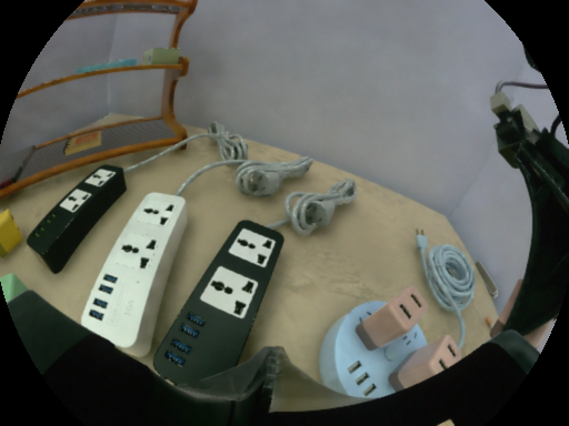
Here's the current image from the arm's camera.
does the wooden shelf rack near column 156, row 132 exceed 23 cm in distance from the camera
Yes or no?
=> Yes.
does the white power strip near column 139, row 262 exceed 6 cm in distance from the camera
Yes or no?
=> Yes.
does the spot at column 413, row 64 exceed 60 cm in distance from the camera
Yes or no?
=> No.
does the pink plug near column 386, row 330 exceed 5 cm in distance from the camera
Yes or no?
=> Yes.
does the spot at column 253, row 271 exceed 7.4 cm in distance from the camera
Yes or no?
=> Yes.
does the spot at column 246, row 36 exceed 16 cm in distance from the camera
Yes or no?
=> Yes.
